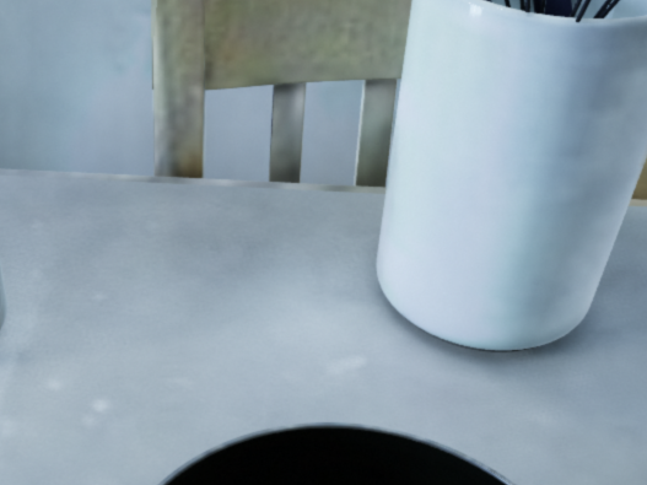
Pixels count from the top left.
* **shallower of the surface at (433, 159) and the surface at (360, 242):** the surface at (433, 159)
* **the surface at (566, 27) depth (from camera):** 0.398 m
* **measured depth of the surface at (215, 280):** 0.542 m
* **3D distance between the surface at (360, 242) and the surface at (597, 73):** 0.204 m
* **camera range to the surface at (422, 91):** 0.450 m
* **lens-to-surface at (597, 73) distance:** 0.410 m
